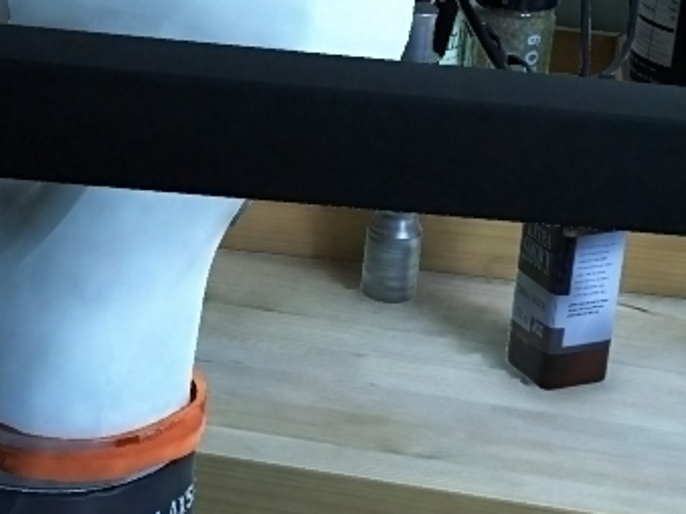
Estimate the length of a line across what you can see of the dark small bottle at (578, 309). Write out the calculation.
Real span ≈ 5.0 cm
Edge pixels: (512, 301), (615, 314)
Span in the image = √((615 - 512)² + (314 - 301)²) = 104 px
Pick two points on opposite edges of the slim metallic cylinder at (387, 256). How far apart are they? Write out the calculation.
Real span ≈ 2.7 cm
Edge pixels: (364, 254), (418, 260)
Span in the image = √((418 - 364)² + (260 - 254)²) = 54 px
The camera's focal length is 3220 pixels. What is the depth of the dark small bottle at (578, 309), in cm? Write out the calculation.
Distance from the camera = focal length × real span / span in the image = 3220 × 5.0 / 104 = 154.8 cm
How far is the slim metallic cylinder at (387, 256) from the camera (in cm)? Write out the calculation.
Distance from the camera = focal length × real span / span in the image = 3220 × 2.7 / 54 = 161.0 cm
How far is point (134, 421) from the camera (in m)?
1.216
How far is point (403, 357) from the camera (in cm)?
156.1
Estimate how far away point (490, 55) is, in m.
1.403
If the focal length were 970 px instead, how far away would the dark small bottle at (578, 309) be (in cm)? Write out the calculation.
Distance from the camera = focal length × real span / span in the image = 970 × 5.0 / 104 = 46.6 cm
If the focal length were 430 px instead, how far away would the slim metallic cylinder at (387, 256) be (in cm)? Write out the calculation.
Distance from the camera = focal length × real span / span in the image = 430 × 2.7 / 54 = 21.5 cm
